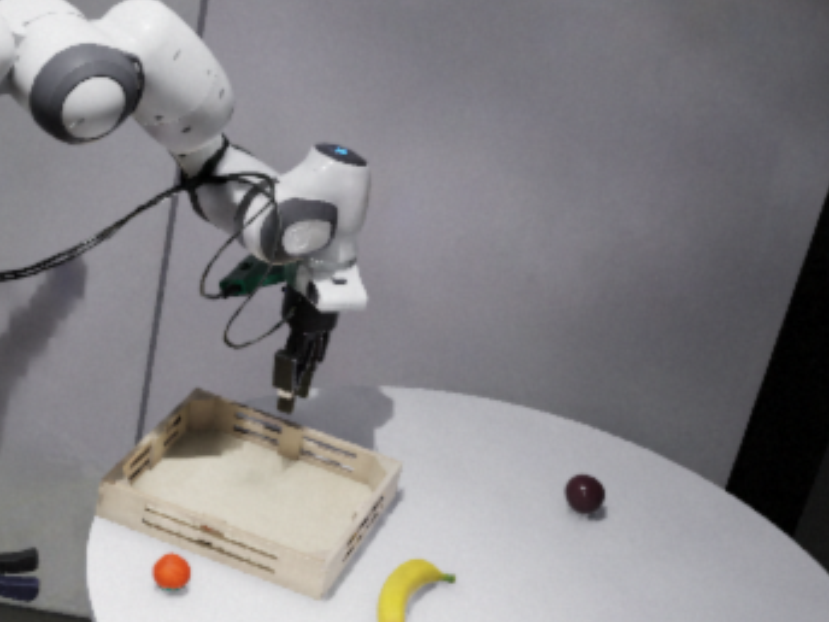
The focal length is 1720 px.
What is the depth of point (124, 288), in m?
2.77
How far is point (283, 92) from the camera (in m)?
2.59
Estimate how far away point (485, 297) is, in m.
2.74
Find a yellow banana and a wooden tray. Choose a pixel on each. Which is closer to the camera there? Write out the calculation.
Yellow banana: at (386, 615), depth ≈ 198.2 cm
Wooden tray: at (172, 473), depth ≈ 220.6 cm
Comparison: 198.2 < 220.6
Closer to the camera: yellow banana
